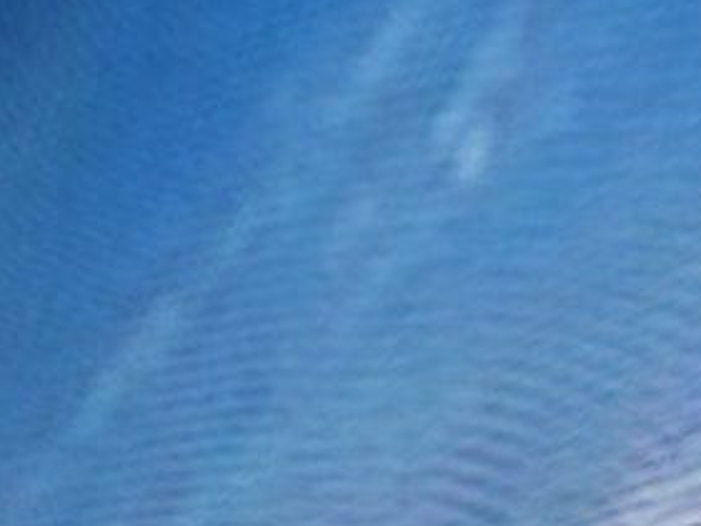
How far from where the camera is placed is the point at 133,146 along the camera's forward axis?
268mm

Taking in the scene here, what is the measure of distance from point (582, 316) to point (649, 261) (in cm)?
1.1

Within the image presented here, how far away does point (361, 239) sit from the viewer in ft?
0.873

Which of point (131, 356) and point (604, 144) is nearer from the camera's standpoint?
point (604, 144)

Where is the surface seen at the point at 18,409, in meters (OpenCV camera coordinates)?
(-0.042, 0.018, 0.286)

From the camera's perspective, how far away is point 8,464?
0.290 m

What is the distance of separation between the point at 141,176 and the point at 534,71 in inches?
1.94

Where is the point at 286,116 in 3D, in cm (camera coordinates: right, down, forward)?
(-0.7, -1.7, 26.1)

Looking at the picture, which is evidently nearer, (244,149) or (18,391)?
(244,149)

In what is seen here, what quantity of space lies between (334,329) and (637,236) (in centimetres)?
3.8

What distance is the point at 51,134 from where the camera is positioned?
0.889ft

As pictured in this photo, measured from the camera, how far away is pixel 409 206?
0.863ft

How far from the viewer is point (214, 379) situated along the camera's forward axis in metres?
0.279

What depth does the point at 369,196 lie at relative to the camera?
0.263 meters

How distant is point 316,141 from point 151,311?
3.2 centimetres

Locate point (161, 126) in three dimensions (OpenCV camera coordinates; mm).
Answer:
(-22, -16, 266)

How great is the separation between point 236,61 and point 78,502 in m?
0.066

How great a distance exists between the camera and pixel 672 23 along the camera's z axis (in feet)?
0.813

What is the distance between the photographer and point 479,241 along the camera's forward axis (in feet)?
0.868

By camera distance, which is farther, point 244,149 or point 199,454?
point 199,454
